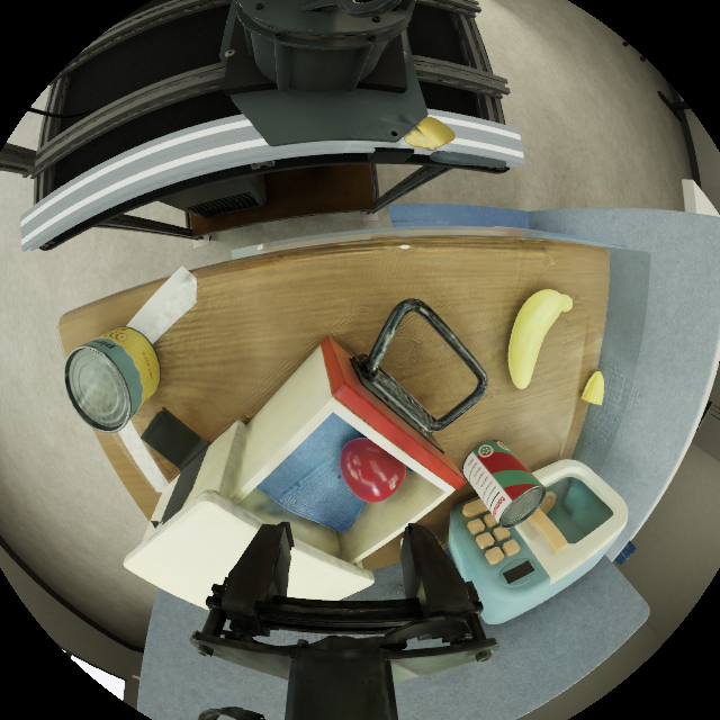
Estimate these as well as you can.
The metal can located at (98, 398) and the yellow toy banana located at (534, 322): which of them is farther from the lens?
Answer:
the yellow toy banana
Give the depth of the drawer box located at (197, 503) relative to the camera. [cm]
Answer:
12.0 cm
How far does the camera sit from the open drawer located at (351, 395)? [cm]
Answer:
13.2 cm
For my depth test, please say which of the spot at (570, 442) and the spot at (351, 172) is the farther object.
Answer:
the spot at (351, 172)
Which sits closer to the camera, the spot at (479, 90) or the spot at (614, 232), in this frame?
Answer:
the spot at (479, 90)
